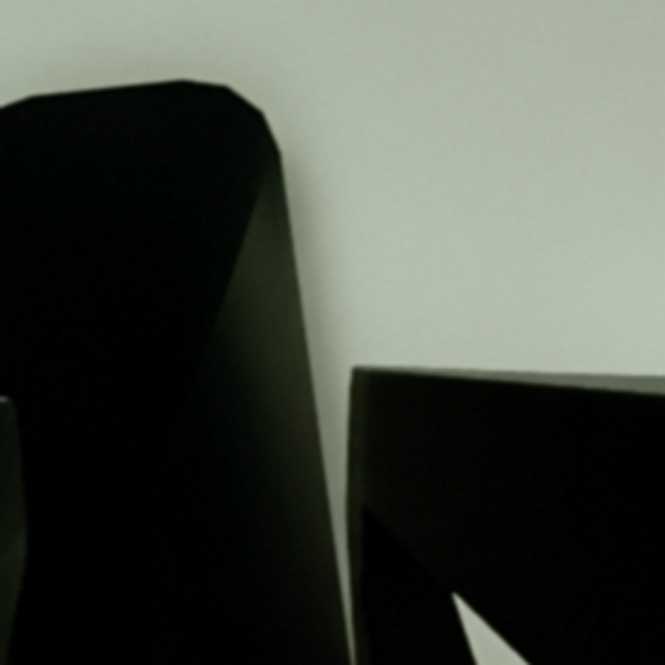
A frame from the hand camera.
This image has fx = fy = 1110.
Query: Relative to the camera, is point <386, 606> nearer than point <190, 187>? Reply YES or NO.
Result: YES.
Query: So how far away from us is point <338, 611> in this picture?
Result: 14.1 cm.
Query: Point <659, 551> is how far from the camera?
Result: 2.7 cm.
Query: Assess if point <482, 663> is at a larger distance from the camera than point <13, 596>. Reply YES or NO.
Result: YES.
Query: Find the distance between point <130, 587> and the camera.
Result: 13.9 cm.
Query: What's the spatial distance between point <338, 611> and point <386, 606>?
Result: 6.6 cm.
